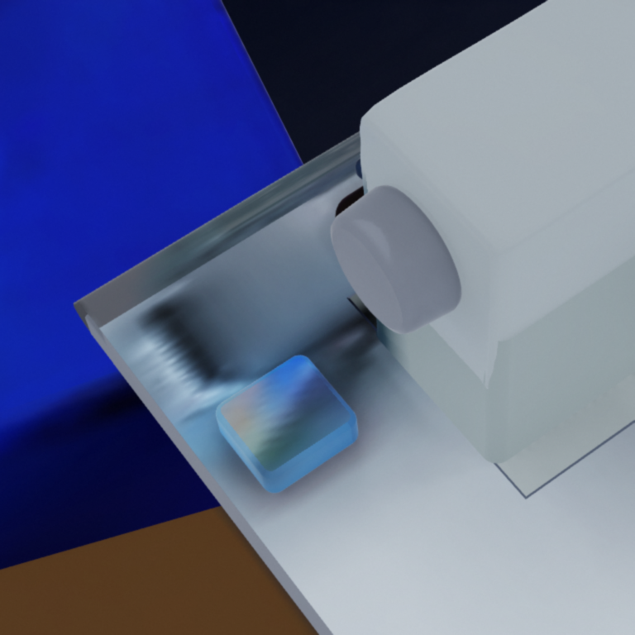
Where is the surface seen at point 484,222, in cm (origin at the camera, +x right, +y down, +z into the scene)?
(8.1, -4.6, 77.5)

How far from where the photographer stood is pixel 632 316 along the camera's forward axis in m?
0.917

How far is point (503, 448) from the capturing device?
0.940m

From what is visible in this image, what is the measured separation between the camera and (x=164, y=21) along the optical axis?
1.496 m

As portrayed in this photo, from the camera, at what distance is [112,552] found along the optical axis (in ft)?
4.554

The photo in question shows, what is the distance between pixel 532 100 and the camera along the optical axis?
31.96 inches

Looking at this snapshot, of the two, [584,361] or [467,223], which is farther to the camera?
[584,361]

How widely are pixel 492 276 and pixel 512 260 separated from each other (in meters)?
0.014

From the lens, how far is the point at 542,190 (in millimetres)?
781

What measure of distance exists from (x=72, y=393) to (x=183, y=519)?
18.1 cm

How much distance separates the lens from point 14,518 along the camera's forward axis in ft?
4.515

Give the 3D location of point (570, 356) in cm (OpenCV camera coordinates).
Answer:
(14.3, 2.2, 90.3)

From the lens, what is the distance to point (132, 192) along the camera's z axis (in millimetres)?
1390

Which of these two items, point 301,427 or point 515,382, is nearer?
point 515,382

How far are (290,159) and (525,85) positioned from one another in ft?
1.946

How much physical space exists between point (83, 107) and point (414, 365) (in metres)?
0.588
